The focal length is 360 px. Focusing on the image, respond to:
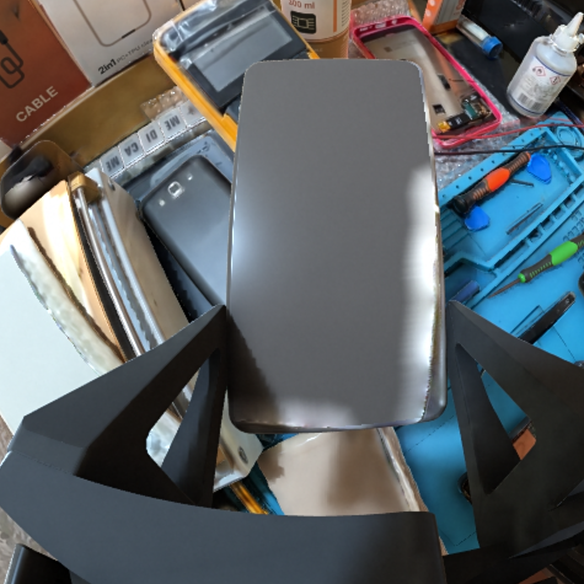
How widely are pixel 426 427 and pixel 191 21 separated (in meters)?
0.324

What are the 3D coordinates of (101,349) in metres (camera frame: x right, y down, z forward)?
(-0.096, 0.031, 0.162)

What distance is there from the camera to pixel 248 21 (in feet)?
0.619

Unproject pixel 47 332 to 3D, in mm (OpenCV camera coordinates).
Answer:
(-129, 25, 158)

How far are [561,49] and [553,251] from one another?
0.570ft

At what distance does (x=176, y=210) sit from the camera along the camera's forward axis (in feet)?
0.854

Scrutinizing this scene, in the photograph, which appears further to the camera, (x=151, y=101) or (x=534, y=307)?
(x=151, y=101)

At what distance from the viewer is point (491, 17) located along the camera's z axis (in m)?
0.255

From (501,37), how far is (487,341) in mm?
378

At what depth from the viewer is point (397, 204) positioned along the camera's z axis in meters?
0.114

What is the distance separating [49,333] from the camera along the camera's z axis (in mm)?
158

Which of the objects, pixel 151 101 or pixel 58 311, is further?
pixel 151 101

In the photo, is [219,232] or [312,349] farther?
[219,232]

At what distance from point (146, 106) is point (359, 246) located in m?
0.271

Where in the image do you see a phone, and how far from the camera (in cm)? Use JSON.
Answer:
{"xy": [322, 196], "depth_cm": 11.6}

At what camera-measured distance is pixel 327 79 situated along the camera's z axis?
0.120 meters

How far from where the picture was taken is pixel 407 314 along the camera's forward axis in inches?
4.37

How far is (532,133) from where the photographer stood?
0.249 meters
